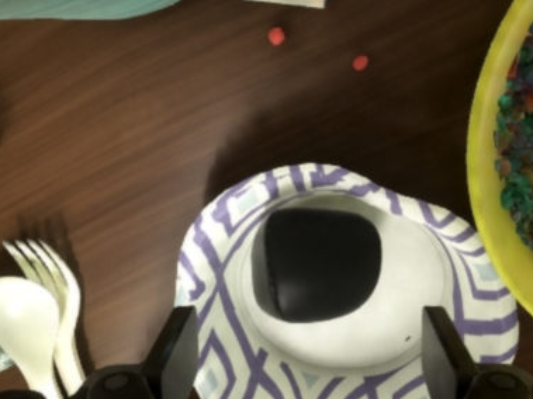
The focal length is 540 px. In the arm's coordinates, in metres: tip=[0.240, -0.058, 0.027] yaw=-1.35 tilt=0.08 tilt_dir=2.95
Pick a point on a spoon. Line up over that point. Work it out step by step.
Spoon: at (31, 339)
Spot straight below the gripper: (315, 268)
Error right in the image ~ -0.142 m
Error up in the image ~ -0.062 m
Image right, in the arm's axes = (cos(yaw), sin(yaw)) = (cos(-1.35), sin(-1.35)) = (0.219, -0.976)
Image up, in the arm's axes = (-sin(yaw), cos(yaw)) = (0.976, 0.219)
Move = error right * image right + error up * image up = -0.142 * (0.219, -0.976) + (-0.062) * (0.976, 0.219) = (-0.092, 0.125) m
Target = tip + move = (0.240, -0.058) + (-0.092, 0.125) = (0.148, 0.067) m
Length of the move = sqrt((-0.092)**2 + 0.125**2) = 0.155 m
Lined up already (within 0.02 m)? 0.155 >= 0.02, so no
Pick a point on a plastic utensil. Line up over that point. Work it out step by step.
Plastic utensil: at (66, 353)
Spot straight below the gripper: (315, 268)
Error right in the image ~ -0.124 m
Error up in the image ~ -0.069 m
Image right, in the arm's axes = (cos(yaw), sin(yaw)) = (cos(-1.35), sin(-1.35)) = (0.219, -0.976)
Image up, in the arm's axes = (-sin(yaw), cos(yaw)) = (0.976, 0.219)
Move = error right * image right + error up * image up = -0.124 * (0.219, -0.976) + (-0.069) * (0.976, 0.219) = (-0.095, 0.106) m
Target = tip + move = (0.240, -0.058) + (-0.095, 0.106) = (0.145, 0.048) m
Length of the move = sqrt((-0.095)**2 + 0.106**2) = 0.142 m
Lined up already (within 0.02 m)? 0.142 >= 0.02, so no
